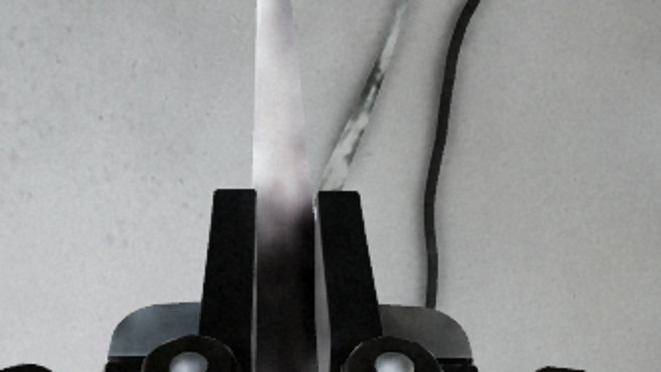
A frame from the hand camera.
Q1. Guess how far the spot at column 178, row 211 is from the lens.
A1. About 44.2 cm

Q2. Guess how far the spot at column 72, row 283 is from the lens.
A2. About 42.7 cm

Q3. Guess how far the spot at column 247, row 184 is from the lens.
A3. About 45.4 cm

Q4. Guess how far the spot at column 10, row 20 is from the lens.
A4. About 38.2 cm

